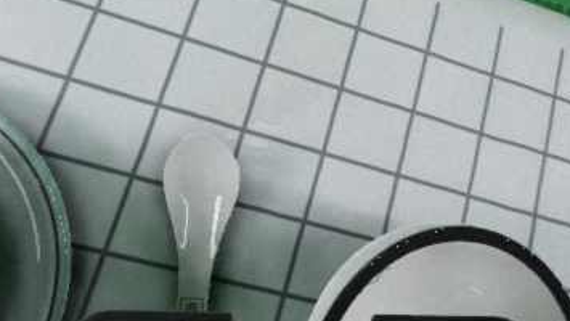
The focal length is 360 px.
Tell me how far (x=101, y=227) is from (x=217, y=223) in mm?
58

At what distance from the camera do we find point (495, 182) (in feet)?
0.711

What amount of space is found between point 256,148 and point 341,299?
0.102 metres

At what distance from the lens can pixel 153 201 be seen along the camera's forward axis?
202 mm

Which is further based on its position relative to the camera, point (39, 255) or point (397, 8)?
point (397, 8)

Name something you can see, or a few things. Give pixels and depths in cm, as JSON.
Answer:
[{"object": "white spoon", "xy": [211, 185], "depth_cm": 20.0}]

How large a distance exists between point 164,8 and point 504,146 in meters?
0.223

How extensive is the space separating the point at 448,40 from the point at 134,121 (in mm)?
193

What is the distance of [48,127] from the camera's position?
0.645 ft

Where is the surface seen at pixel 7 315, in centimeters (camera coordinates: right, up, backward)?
(-12.3, -6.6, -19.0)

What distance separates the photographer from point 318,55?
20.5 centimetres

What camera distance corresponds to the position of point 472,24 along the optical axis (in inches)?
8.35

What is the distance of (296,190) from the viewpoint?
208 millimetres

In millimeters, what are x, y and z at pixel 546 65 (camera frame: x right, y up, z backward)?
(178, 66, -217)

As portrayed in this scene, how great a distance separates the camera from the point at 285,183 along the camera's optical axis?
0.207m

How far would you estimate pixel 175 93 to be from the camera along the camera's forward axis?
0.200m
